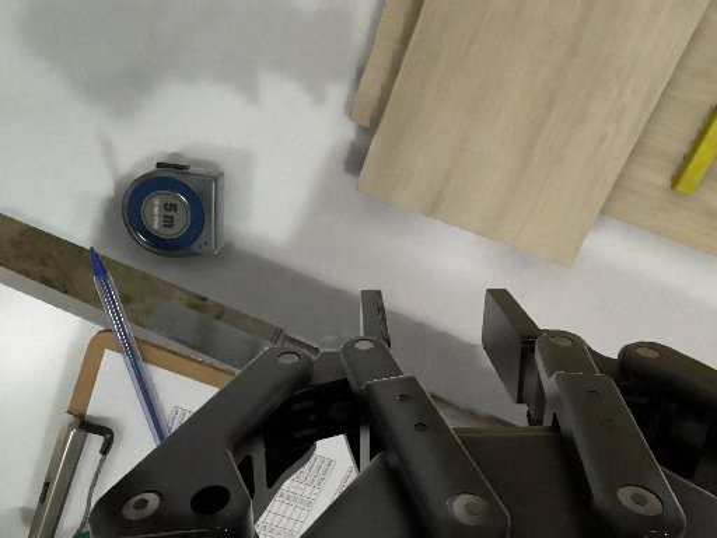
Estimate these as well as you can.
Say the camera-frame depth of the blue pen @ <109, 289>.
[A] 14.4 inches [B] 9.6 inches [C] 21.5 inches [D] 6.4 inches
[B]
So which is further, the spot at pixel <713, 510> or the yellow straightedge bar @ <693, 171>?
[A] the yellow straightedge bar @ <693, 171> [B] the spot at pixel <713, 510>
[A]
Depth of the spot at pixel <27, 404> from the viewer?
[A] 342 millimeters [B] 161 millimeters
[A]
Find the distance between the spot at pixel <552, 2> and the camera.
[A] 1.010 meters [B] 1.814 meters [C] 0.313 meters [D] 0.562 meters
[C]
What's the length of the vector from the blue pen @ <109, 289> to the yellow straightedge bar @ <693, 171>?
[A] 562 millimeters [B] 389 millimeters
[B]
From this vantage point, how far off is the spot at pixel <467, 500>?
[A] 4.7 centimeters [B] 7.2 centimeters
[B]
